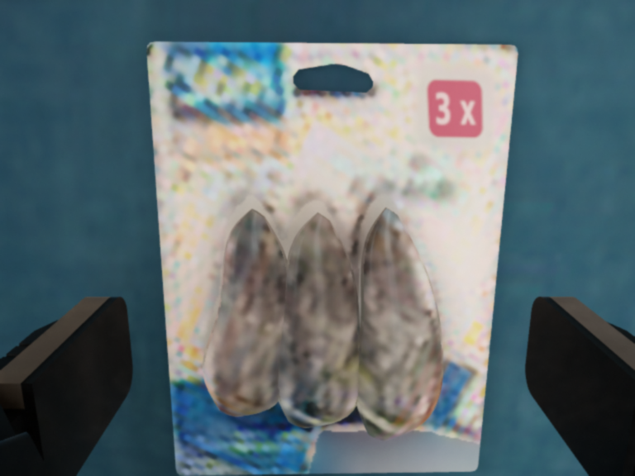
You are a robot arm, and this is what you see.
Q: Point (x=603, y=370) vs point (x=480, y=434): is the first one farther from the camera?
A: no
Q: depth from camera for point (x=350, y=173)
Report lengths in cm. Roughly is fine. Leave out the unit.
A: 19
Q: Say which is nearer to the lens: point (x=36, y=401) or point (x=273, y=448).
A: point (x=36, y=401)
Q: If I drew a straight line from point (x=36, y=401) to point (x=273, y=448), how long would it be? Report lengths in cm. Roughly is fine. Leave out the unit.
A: 16
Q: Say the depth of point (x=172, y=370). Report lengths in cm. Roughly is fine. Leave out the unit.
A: 21
